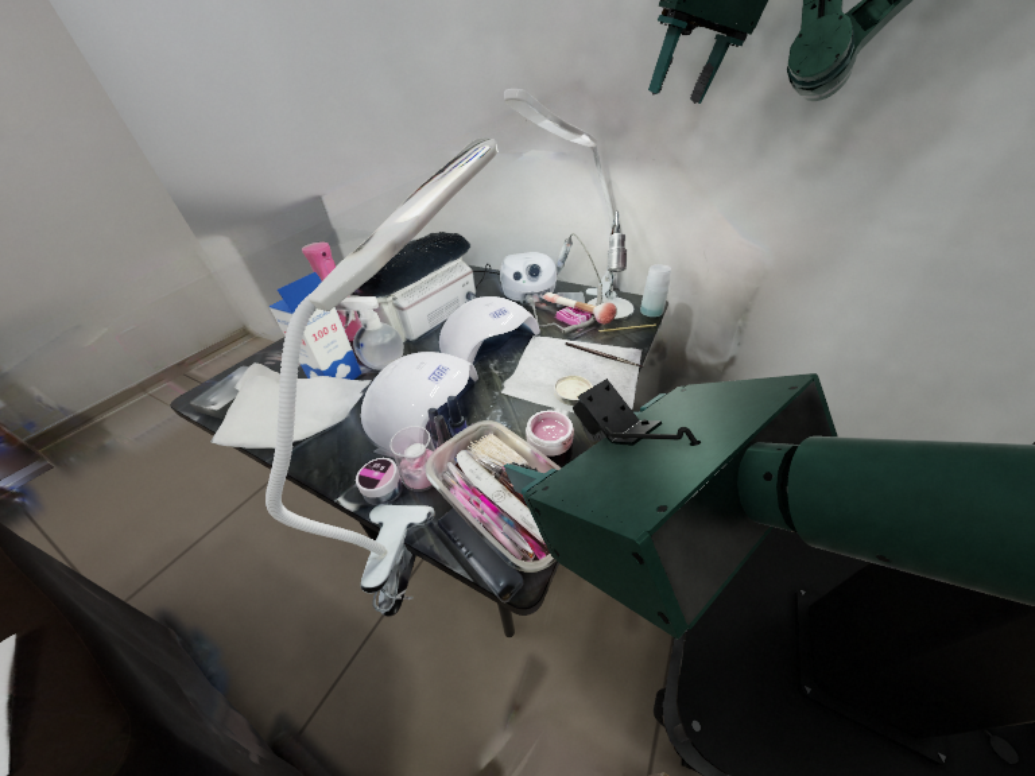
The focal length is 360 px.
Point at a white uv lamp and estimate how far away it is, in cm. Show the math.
Position in the image: (409, 384)
Edge pixels: (370, 439), (448, 354)
Apparent size = sqrt((448 - 370)^2 + (439 - 354)^2) = 115 px
Real size: about 17.3 cm
Distance from the camera = focal length * real size / apparent size = 360 * 17.3 / 115 = 54.2 cm
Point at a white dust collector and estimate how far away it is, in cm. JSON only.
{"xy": [446, 283], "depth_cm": 76.6}
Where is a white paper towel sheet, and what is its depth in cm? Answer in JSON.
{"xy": [539, 381], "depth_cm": 62.8}
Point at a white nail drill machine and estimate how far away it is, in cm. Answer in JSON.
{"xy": [531, 266], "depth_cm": 80.9}
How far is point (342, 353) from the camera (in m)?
0.623
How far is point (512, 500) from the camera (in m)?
0.423
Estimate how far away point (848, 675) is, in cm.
51.4
